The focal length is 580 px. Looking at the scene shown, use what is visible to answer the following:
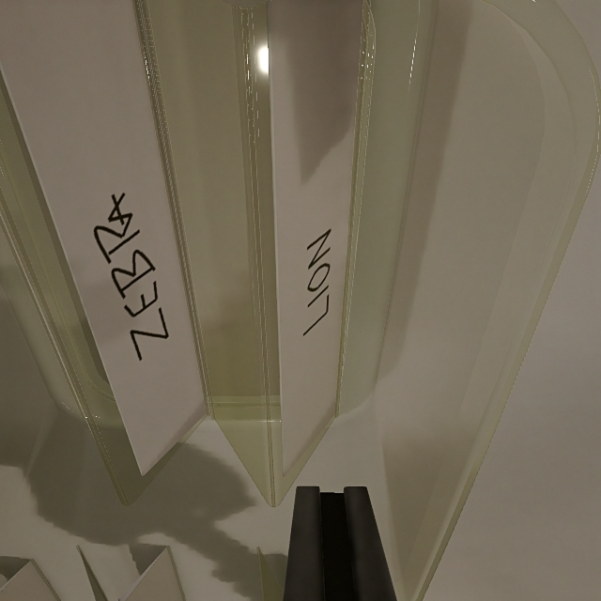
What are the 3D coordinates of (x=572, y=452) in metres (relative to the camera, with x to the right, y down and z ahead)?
(0.147, 0.082, 0.311)

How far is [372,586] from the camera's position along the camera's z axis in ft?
0.295

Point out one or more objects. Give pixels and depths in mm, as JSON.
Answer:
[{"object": "lion name plate stand", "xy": [263, 331], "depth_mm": 174}]

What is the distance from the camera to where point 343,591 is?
9.0 cm

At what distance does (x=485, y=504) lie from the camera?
0.350 meters

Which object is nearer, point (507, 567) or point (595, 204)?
point (595, 204)

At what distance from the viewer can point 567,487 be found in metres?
0.337

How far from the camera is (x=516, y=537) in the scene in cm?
37.9

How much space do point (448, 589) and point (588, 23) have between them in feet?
1.327

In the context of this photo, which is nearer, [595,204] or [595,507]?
[595,204]

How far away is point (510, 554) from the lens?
1.300 ft

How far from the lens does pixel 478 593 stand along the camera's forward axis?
441 mm

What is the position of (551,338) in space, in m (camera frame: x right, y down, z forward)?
(0.110, 0.017, 0.251)

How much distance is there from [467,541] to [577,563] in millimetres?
92

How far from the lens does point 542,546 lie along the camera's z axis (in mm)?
388

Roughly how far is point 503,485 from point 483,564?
0.357 ft
